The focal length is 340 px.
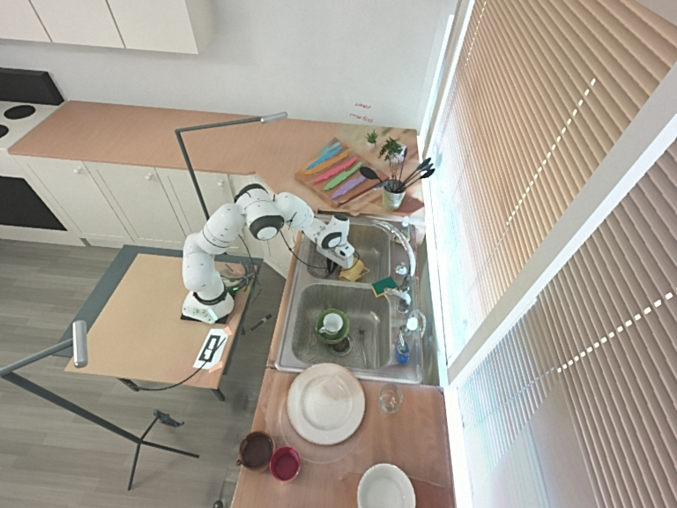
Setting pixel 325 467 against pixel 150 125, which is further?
pixel 150 125

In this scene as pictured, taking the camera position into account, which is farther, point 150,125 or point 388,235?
point 150,125

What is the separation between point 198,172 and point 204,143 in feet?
0.788

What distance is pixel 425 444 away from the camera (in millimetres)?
1115

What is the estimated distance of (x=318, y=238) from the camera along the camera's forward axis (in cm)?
148.1

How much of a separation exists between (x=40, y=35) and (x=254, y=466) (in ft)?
7.730

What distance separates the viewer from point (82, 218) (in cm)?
246.2

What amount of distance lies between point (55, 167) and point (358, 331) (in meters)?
2.126

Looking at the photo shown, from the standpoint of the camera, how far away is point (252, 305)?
8.027ft

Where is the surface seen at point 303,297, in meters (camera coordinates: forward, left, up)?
(1.511, 0.155, -0.195)

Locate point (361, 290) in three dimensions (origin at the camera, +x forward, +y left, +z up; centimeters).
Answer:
(151.1, -10.4, -16.3)

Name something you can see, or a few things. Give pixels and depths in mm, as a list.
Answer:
- wooden board [334,145]: 2127 mm
- brown cup [253,457]: 1062 mm
- clear drinking glass [392,405]: 1136 mm
- red cup [284,471]: 1045 mm
- large white plate [328,399]: 1186 mm

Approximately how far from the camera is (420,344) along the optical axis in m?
1.342

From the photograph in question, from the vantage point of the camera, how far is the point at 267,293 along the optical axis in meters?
2.518

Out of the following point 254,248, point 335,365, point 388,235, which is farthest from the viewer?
point 254,248

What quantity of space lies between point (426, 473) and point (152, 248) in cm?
162.4

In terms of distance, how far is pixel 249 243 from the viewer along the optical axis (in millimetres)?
2545

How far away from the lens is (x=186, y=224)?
240.9 centimetres
